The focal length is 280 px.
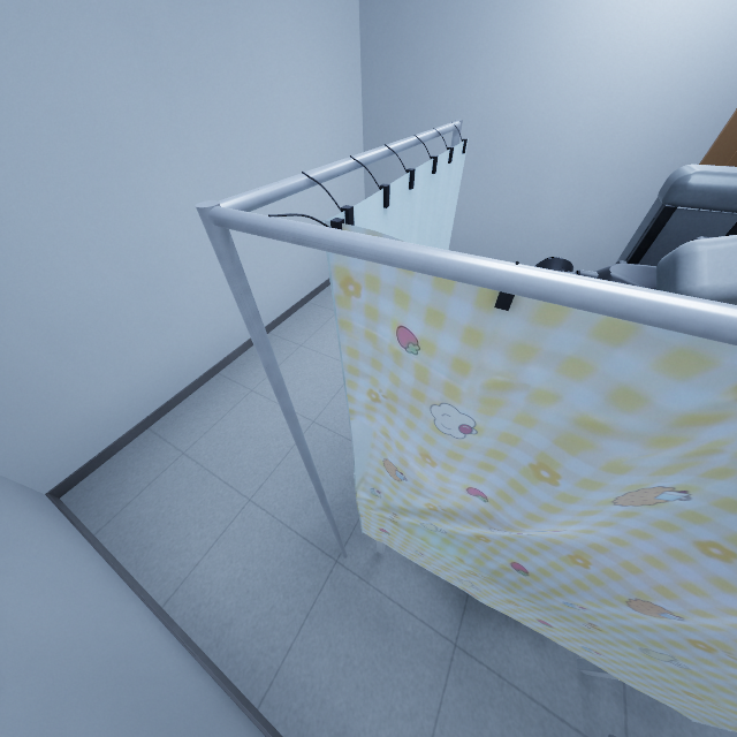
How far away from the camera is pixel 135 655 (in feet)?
2.86

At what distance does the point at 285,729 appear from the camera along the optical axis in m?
1.03

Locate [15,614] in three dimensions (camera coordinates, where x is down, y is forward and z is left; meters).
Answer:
(0.614, 0.697, 0.882)

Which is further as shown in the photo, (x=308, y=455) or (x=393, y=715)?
(x=393, y=715)

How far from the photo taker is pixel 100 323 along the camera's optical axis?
152.9 centimetres

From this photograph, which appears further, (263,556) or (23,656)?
(263,556)

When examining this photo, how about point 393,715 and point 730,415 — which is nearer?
point 730,415

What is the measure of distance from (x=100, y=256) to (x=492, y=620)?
2.56 m

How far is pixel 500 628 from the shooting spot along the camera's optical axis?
3.937 feet

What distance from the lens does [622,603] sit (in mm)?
503

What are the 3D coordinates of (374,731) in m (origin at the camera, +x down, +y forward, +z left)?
(1.326, 1.017, -0.023)

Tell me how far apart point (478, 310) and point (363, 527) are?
1006 mm

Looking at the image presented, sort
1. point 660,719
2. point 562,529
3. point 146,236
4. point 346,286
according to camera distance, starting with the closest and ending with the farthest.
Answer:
point 346,286 → point 562,529 → point 660,719 → point 146,236

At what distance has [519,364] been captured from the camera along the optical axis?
27.6cm

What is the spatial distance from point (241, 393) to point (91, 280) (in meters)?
1.06

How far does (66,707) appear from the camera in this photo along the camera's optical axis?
1.888ft

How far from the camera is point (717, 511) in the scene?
12.59 inches

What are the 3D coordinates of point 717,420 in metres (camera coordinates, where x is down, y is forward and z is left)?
(0.041, 0.219, -0.274)

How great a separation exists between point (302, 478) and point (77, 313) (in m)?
1.47

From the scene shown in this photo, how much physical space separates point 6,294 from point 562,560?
2.17 meters

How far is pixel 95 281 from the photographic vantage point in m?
1.45

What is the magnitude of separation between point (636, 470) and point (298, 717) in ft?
4.99

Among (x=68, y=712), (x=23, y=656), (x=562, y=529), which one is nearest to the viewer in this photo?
(x=562, y=529)
